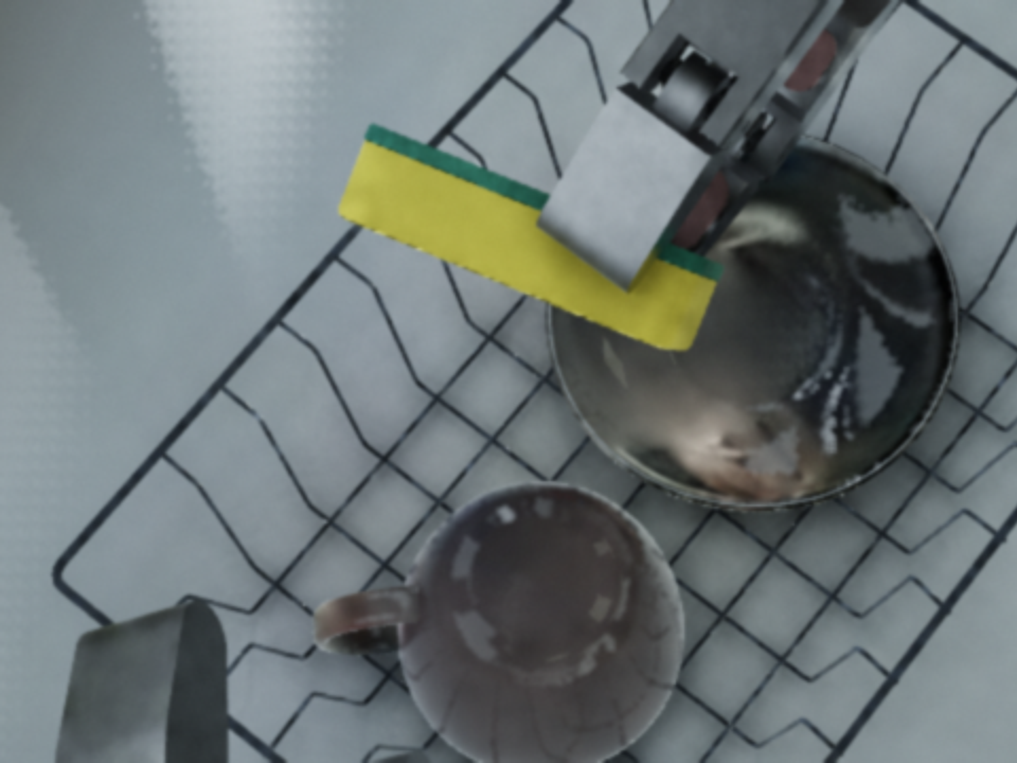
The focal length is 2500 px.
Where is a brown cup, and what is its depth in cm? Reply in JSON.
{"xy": [554, 575], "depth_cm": 86.0}
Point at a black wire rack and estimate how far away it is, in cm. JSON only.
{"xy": [890, 683], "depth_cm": 84.6}
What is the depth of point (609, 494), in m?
0.956
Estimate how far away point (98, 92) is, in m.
1.015
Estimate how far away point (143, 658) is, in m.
0.636
